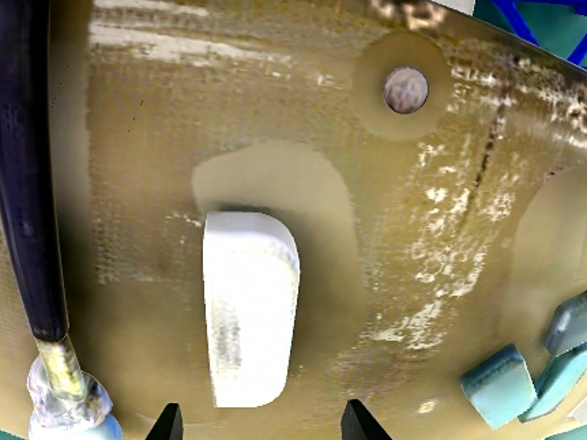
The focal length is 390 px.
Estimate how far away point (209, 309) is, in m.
0.119
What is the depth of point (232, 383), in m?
0.136
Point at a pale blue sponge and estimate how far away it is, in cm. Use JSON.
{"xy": [499, 405], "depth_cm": 17.6}
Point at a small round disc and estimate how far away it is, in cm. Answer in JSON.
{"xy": [399, 94], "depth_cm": 11.4}
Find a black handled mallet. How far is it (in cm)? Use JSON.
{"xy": [25, 33], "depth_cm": 9.2}
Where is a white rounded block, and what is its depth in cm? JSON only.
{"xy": [247, 245], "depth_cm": 11.2}
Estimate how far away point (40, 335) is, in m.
0.135
